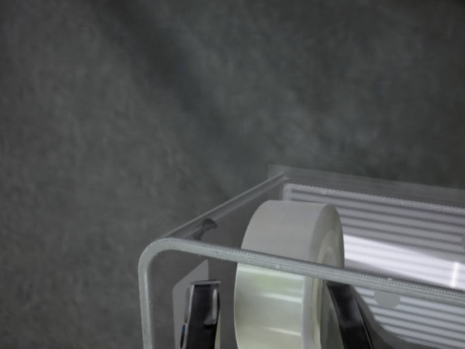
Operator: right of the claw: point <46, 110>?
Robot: No.
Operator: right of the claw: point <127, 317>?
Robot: No.
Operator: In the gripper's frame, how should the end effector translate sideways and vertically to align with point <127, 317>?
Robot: 55 millimeters to the left, 51 millimeters down.
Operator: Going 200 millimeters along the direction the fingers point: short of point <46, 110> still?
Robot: No.
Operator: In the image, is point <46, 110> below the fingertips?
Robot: No.
